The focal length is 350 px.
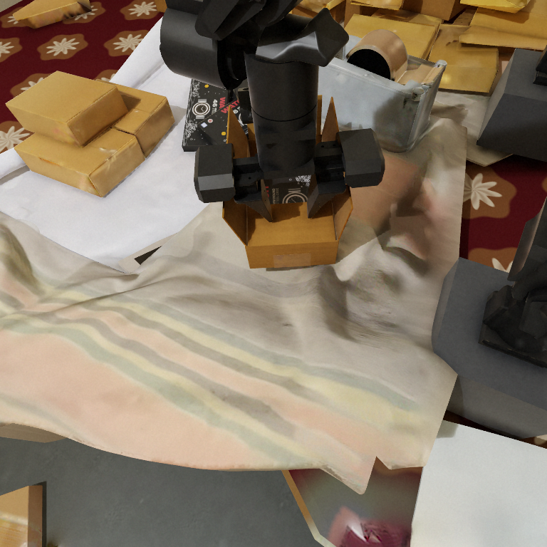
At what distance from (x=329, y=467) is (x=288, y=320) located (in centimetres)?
15.9

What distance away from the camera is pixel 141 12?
1041 mm

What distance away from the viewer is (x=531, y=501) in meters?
0.360

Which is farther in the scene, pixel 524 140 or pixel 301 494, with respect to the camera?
pixel 524 140

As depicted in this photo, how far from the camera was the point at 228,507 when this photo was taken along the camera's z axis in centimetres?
81.2

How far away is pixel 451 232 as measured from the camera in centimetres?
50.6

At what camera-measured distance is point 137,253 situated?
0.543m

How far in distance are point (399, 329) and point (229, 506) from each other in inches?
26.29

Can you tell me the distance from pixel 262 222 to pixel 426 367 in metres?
0.242

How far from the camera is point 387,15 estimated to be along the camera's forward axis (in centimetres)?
83.0

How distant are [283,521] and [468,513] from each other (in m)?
0.556

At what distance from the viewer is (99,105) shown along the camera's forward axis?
627mm

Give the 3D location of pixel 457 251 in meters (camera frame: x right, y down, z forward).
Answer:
(0.257, -0.030, 0.490)

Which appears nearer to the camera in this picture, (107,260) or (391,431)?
(391,431)

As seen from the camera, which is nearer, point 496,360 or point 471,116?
point 496,360

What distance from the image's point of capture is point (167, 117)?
724 mm

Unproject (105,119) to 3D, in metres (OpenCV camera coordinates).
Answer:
(-0.310, -0.285, 0.649)
